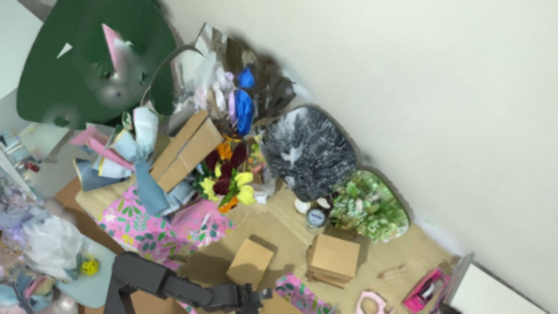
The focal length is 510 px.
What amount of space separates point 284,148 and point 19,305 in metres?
1.40

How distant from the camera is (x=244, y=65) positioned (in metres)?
1.87

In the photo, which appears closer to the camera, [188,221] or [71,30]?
[188,221]

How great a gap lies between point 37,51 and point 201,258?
997 millimetres

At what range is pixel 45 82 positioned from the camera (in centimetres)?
189.2

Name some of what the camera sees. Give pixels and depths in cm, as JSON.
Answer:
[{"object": "pink wrapping sheet", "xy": [187, 220], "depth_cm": 185.3}, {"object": "long cardboard box", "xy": [204, 139], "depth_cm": 171.1}, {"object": "green leafy plant", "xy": [371, 198], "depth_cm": 177.9}]

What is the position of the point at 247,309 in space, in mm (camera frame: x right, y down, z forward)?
(-95, 455, 1529)

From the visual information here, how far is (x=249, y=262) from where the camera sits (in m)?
1.74

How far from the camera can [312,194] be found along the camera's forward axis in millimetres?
1757

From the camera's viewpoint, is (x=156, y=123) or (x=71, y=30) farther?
(x=71, y=30)

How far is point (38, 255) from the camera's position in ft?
7.05

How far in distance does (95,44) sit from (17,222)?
899 millimetres

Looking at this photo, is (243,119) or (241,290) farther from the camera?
(243,119)

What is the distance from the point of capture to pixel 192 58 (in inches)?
74.02

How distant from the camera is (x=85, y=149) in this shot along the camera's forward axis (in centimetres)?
183.3

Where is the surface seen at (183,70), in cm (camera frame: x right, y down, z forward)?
(-34.8, -31.6, 186.3)

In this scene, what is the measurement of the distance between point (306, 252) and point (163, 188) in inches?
22.29

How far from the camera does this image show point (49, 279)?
2.18 metres
